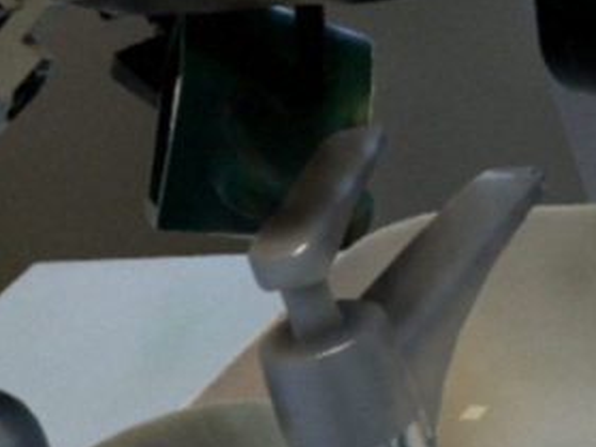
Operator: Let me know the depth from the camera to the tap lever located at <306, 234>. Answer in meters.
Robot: 1.74 m
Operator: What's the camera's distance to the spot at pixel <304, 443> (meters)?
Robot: 1.75 m
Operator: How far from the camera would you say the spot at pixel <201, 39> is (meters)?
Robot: 2.01 m
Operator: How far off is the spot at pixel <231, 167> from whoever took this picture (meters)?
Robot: 1.98 m
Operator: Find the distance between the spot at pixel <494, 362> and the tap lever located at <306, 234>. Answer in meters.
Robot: 0.46 m
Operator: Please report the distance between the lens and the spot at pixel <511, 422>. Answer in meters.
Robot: 2.17 m
